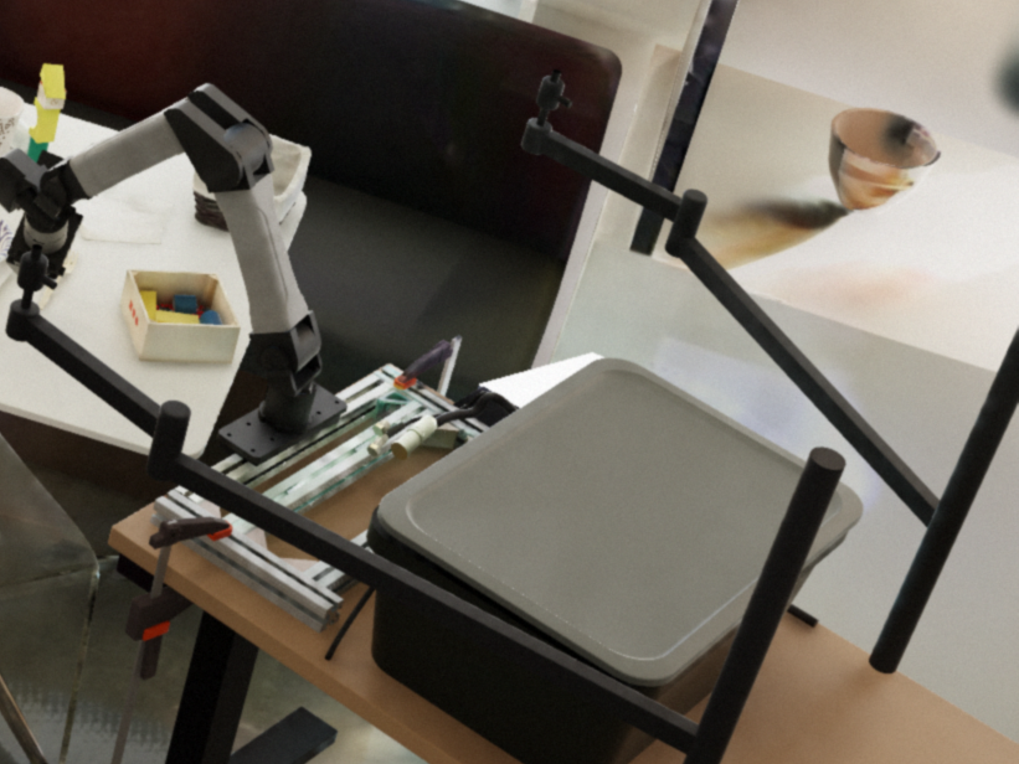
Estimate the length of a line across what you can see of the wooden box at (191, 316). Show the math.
Real span: about 16.4 cm
Edge pixels: (122, 315), (237, 318)
Span in the image = sqrt((237 - 122)^2 + (318 - 315)^2) = 115 px
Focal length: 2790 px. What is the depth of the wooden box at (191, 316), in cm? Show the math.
Distance = focal length * real span / span in the image = 2790 * 16.4 / 115 = 397.9 cm
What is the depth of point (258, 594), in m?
3.40
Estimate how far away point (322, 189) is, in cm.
476.2
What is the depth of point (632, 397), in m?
3.56
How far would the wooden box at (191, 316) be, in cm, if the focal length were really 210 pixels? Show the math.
Distance = focal length * real span / span in the image = 210 * 16.4 / 115 = 29.9 cm
